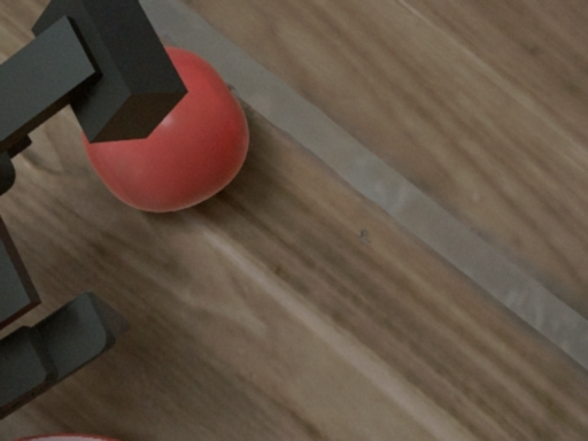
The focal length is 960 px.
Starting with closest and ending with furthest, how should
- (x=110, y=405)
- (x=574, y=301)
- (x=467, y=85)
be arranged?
1. (x=110, y=405)
2. (x=574, y=301)
3. (x=467, y=85)

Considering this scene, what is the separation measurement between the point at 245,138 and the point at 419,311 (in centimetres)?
12.4

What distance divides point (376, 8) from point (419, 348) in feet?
0.624

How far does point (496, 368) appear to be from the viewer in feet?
1.545

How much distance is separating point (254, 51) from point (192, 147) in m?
0.111

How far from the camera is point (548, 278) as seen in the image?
0.489 m

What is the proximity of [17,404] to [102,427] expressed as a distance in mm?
133

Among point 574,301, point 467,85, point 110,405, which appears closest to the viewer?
point 110,405

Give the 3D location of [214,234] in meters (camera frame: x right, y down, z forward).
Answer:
(-0.040, 0.007, 0.477)

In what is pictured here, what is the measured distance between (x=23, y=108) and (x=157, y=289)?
20.3 centimetres

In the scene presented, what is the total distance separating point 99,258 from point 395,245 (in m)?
0.148

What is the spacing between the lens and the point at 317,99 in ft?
1.663

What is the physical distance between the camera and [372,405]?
45.8 cm

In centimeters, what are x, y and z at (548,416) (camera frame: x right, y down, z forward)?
(12.4, 9.6, 46.6)

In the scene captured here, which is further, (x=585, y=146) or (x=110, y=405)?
(x=585, y=146)

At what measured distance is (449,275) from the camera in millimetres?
484

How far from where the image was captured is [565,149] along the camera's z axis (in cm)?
51.3

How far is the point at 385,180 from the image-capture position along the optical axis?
49.6cm

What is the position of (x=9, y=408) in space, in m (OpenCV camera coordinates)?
(-0.093, 0.062, 0.314)

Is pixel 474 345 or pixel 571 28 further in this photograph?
pixel 571 28

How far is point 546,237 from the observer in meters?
0.496

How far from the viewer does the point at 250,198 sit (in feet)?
1.592

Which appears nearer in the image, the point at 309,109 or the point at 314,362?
the point at 314,362
